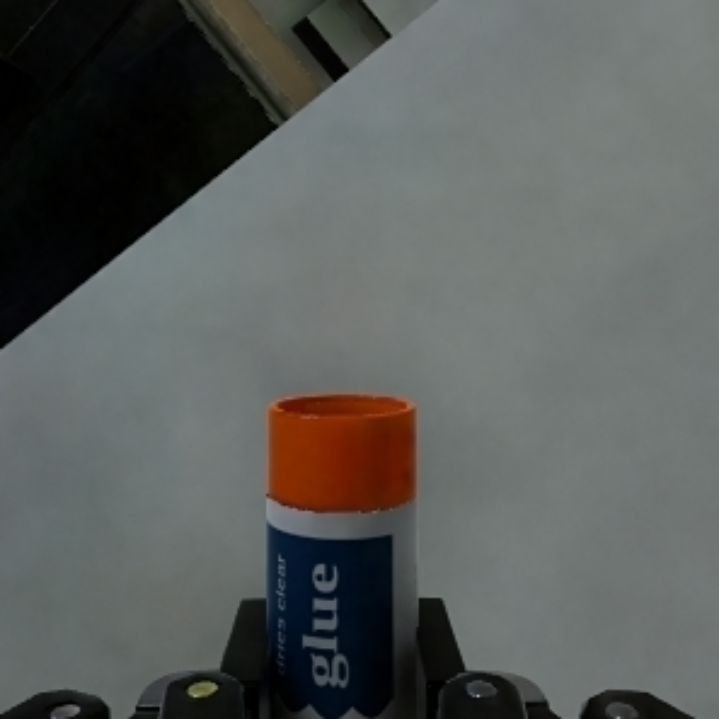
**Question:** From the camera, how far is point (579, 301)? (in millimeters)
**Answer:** approximately 232 mm

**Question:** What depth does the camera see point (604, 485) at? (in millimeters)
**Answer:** approximately 237 mm

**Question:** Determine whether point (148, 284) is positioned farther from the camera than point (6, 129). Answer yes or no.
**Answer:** no

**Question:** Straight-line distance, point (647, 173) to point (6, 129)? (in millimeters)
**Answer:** approximately 931 mm

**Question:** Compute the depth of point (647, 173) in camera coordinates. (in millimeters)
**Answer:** approximately 229 mm

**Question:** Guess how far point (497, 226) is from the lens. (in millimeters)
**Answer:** approximately 230 mm

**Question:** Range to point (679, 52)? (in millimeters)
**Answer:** approximately 225 mm

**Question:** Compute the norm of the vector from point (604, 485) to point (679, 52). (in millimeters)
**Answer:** approximately 118 mm

